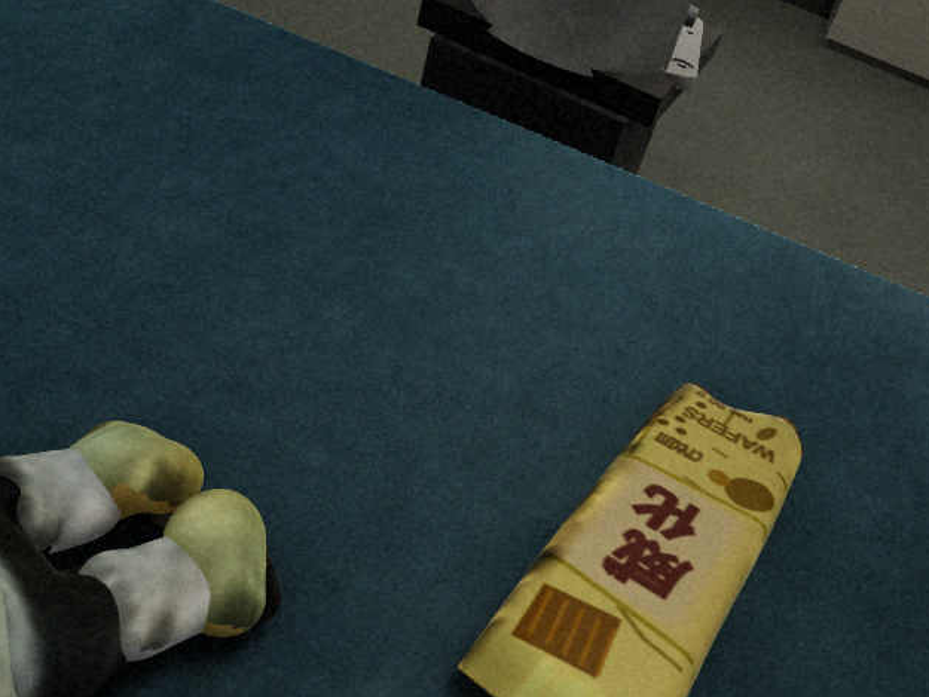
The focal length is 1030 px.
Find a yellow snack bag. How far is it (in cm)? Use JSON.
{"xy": [672, 563], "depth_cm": 32.5}
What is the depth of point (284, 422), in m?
0.354
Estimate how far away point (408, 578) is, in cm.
31.8
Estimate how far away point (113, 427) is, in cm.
28.3
